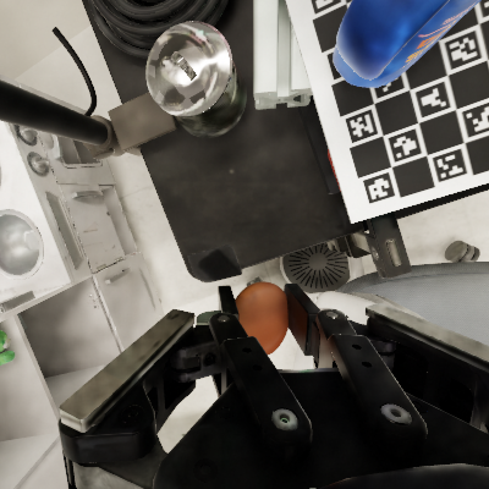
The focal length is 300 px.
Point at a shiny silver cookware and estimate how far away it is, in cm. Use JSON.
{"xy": [191, 78], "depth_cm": 18.5}
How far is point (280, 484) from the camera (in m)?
0.060
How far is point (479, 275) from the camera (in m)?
0.443
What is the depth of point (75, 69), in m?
1.071
